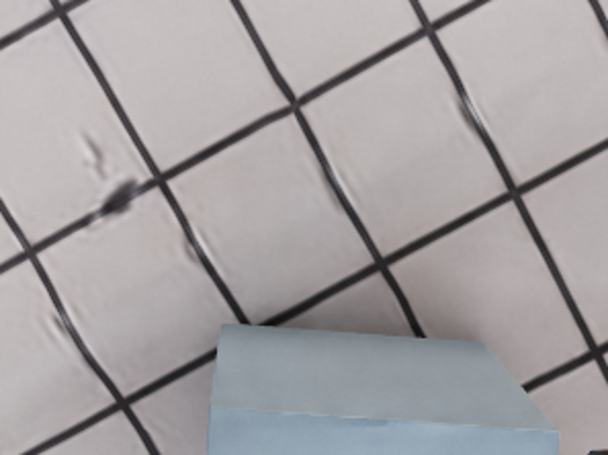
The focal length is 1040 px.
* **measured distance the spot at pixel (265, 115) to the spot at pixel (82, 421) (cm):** 9.3
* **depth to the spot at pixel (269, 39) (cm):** 26.0
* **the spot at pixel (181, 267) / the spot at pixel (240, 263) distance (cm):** 1.5
